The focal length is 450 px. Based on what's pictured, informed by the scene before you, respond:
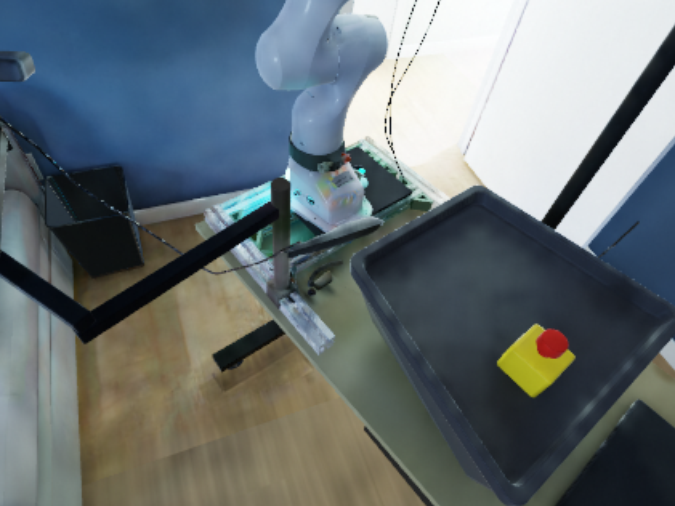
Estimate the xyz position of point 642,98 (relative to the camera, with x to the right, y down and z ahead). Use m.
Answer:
(0.479, -0.244, 0.710)

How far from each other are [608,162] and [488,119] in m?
0.683

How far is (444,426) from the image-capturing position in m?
0.681

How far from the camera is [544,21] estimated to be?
1756 millimetres

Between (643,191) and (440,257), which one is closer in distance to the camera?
(440,257)

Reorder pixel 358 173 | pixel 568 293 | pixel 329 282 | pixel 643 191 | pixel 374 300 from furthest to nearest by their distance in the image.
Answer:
1. pixel 643 191
2. pixel 358 173
3. pixel 329 282
4. pixel 568 293
5. pixel 374 300

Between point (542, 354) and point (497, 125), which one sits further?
point (497, 125)

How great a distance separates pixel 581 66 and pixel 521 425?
4.977 ft

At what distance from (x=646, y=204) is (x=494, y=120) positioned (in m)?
0.745

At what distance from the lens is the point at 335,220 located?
0.983 meters

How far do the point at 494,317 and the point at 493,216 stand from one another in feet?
0.776

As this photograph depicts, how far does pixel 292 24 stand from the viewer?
2.347 feet

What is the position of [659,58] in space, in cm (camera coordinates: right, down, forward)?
(47.6, -28.8, 66.7)

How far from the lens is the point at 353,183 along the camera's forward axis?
0.969 meters

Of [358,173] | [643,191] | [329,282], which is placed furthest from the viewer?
[643,191]

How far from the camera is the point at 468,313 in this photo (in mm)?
737

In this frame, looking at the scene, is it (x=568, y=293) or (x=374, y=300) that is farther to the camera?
(x=568, y=293)

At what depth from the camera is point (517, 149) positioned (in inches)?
80.40

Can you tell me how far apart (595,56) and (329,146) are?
4.067 ft

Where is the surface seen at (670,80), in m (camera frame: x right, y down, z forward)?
(1.016, -0.526, 1.376)

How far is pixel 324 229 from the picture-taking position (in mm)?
977

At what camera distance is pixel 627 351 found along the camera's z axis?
723 millimetres

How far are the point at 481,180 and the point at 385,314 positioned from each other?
1834 millimetres
